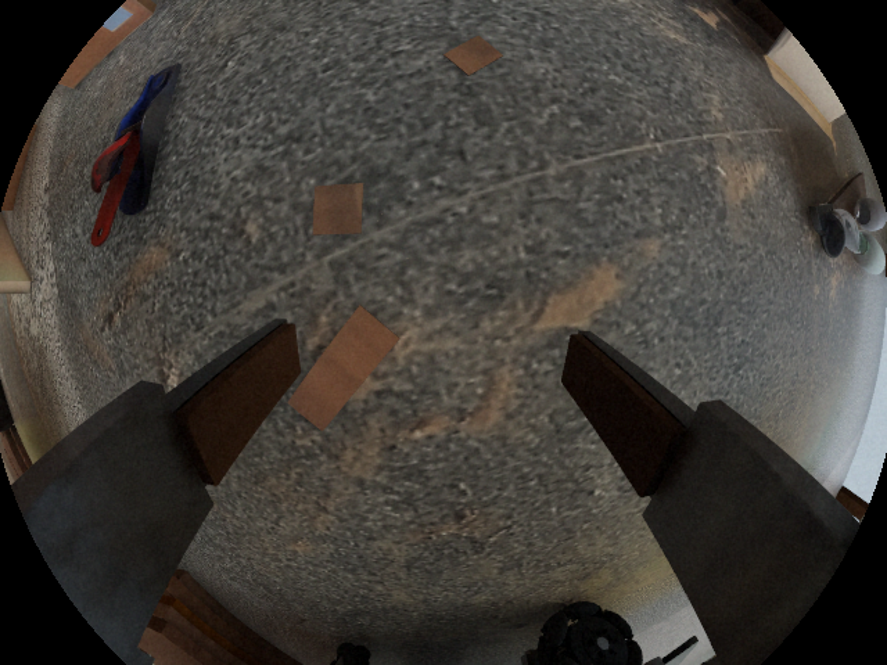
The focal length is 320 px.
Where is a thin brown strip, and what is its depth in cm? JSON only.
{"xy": [347, 363], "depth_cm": 18.5}
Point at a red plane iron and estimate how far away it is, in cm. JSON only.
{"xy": [132, 155], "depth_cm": 13.2}
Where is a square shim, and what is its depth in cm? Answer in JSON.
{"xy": [463, 58], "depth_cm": 14.8}
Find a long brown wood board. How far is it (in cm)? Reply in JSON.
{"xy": [227, 615], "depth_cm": 25.1}
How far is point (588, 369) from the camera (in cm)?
7.0
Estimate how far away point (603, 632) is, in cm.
19.9
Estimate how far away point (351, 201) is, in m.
0.166
